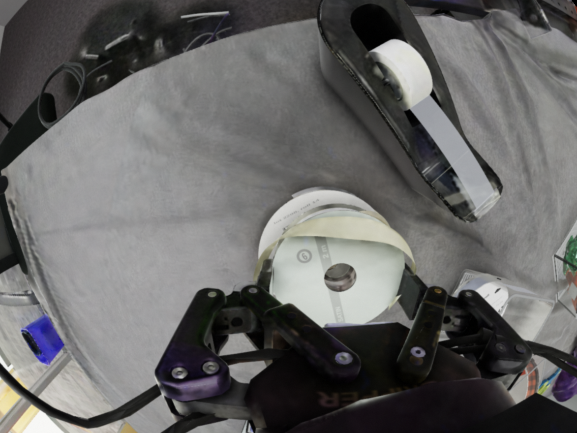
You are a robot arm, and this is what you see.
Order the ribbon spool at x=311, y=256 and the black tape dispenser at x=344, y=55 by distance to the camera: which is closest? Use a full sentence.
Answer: Checking the ribbon spool at x=311, y=256 against the black tape dispenser at x=344, y=55, the one with less depth is the black tape dispenser.
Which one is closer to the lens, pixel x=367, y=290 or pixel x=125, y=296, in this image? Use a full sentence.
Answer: Of pixel x=367, y=290 and pixel x=125, y=296, the lower depth value goes to pixel x=367, y=290.
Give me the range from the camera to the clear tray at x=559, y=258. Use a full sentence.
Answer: The z-distance from the camera to the clear tray at x=559, y=258 is 18.7 cm.
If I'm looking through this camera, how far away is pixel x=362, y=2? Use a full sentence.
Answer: In camera coordinates, pixel x=362, y=2 has a depth of 9.8 cm.
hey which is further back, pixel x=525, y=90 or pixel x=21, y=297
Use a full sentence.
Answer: When pixel x=525, y=90 and pixel x=21, y=297 are compared by camera distance, the farther is pixel x=21, y=297.
